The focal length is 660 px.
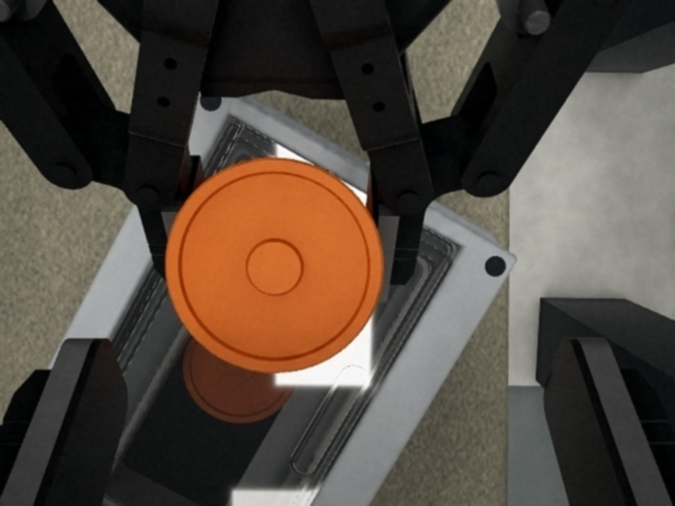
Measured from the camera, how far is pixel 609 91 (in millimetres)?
1042

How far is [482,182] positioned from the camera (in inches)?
5.98

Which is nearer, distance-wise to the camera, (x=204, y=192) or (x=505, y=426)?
(x=204, y=192)

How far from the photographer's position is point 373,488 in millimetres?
271

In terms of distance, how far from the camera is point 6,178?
34.7 cm

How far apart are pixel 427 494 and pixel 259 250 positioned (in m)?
0.275

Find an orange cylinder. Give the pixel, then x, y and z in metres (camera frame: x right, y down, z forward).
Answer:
(266, 252), at (-0.016, 0.000, 0.145)

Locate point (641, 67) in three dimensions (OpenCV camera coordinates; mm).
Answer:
(453, -276, 984)

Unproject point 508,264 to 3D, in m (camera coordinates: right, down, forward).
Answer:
(0.067, 0.004, 0.260)

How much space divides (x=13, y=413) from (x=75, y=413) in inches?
0.52

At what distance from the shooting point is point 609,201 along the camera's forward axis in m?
1.065

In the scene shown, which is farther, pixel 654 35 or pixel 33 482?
pixel 654 35

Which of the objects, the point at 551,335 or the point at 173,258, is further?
the point at 551,335

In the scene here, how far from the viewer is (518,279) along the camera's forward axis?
1.079 meters

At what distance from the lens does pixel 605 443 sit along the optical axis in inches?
3.99

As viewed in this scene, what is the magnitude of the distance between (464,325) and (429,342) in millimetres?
15

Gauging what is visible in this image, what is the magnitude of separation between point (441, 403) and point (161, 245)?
233mm

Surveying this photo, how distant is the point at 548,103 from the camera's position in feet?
0.452
